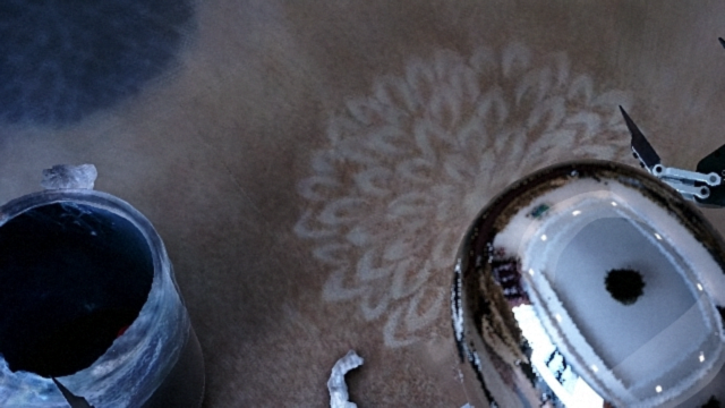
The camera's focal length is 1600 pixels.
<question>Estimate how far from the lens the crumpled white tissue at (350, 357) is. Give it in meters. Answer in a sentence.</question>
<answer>In this image, the depth of the crumpled white tissue at (350, 357) is roughly 1.85 m.</answer>
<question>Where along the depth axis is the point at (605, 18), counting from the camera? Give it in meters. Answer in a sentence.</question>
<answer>The point at (605, 18) lies at roughly 2.06 m from the camera.</answer>
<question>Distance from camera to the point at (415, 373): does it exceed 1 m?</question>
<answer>yep</answer>
